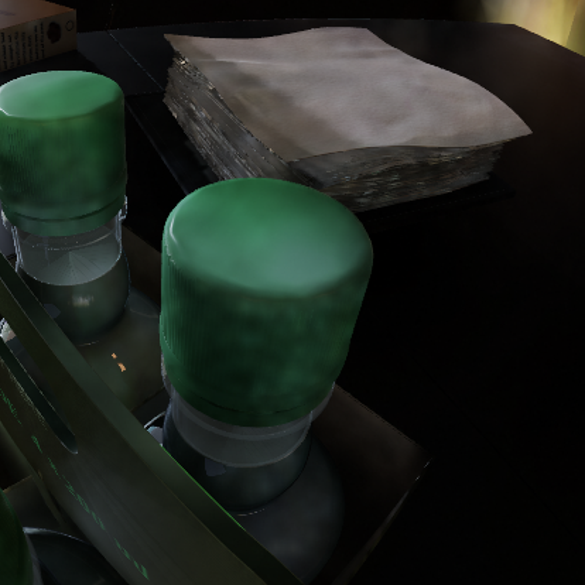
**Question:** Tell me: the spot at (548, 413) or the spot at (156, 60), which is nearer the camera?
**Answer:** The closer one is the spot at (548, 413).

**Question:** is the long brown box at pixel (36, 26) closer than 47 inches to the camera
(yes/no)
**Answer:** Yes.

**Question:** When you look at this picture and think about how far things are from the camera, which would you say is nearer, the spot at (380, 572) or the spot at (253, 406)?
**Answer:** The nearer one is the spot at (253, 406).

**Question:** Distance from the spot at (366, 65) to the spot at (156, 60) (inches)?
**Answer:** Looks like 11.9 inches.

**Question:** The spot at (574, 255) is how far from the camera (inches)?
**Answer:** Around 14.8 inches.

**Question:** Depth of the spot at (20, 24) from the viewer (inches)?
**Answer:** Maybe 18.5 inches.

